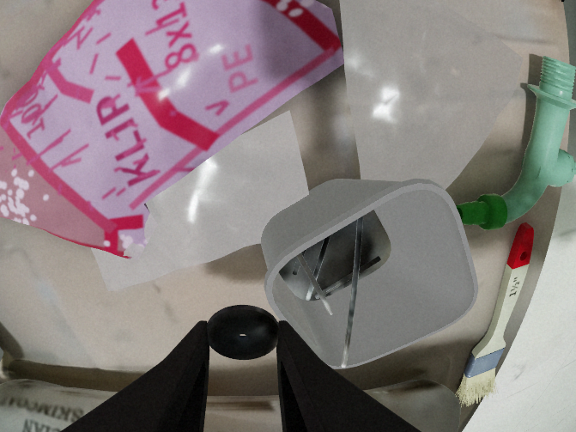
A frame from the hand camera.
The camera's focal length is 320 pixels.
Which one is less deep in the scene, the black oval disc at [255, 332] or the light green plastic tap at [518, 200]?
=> The black oval disc
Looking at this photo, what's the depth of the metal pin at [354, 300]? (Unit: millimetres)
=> Approx. 151 millimetres
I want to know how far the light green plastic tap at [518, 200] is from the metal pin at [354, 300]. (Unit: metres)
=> Approx. 0.115 metres
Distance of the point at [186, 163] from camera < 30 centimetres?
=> Yes
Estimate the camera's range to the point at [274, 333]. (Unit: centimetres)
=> Approx. 10.7 centimetres
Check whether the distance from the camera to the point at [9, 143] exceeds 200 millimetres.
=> No
